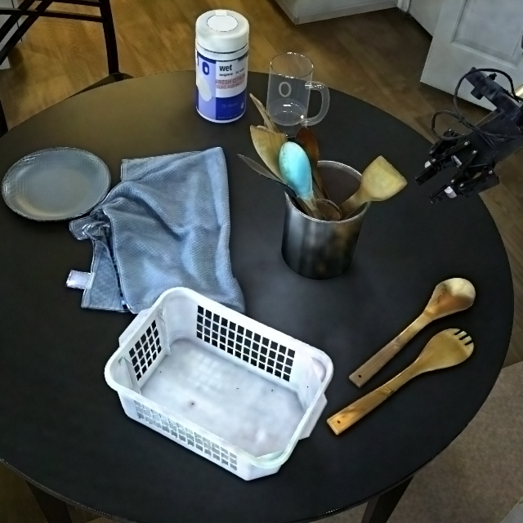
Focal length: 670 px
**Question:** need width of the white basket at (184,404)
[A] 56.1 cm [B] 34.2 cm [C] 20.8 cm
**Answer:** [C] 20.8 cm

**Question:** What's the depth of the wooden spoon at (459,294) in this frame?
[A] 302.4 cm [B] 188.4 cm [C] 117.4 cm
**Answer:** [C] 117.4 cm

**Question:** The white basket at (184,404) — real length?
[A] 30.0 cm [B] 46.3 cm
**Answer:** [A] 30.0 cm

